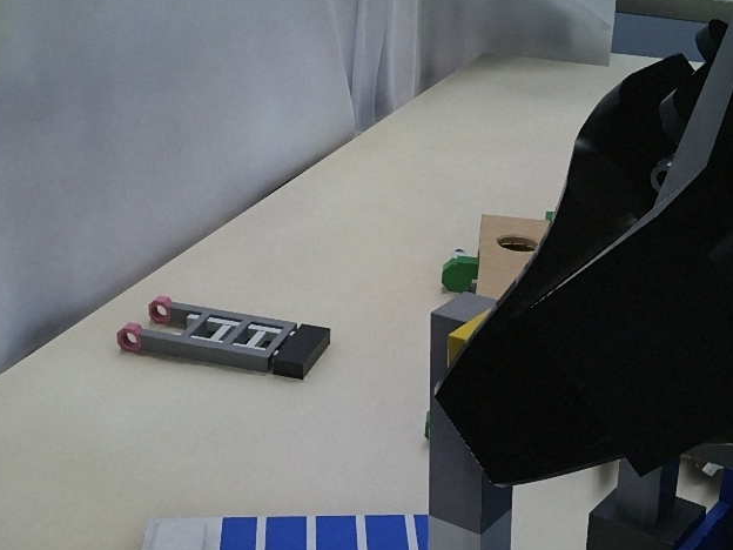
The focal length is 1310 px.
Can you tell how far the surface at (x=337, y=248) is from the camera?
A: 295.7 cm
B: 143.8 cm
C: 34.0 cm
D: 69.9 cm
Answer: D
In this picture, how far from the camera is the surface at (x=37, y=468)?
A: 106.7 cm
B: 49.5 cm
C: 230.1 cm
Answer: B
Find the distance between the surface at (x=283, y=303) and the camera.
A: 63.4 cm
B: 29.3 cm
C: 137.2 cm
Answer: A
